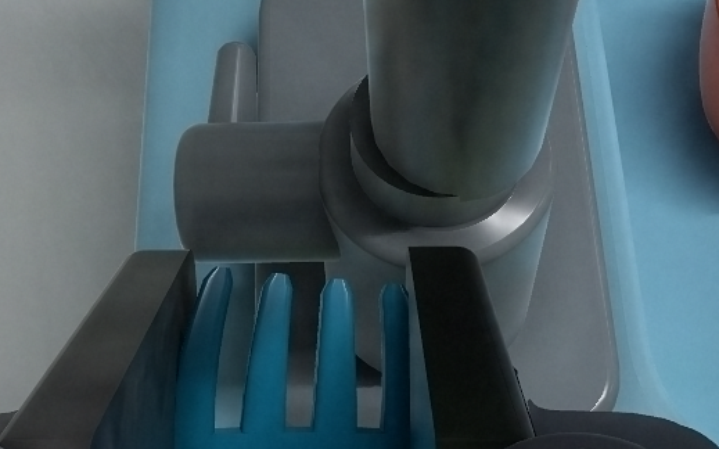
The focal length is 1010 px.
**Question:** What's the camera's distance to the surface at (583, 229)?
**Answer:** It's 0.144 meters away.

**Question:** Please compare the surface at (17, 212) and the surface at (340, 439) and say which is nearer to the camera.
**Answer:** The surface at (340, 439) is in front.

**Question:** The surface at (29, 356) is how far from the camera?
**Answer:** Maybe 0.258 meters.

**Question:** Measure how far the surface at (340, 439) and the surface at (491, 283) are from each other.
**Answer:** Close to 0.028 meters.

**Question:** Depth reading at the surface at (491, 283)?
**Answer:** The surface at (491, 283) sits about 0.108 meters away.

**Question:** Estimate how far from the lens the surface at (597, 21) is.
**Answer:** Somewhere near 0.178 meters.

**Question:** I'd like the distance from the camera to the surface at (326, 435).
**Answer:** About 0.089 meters.

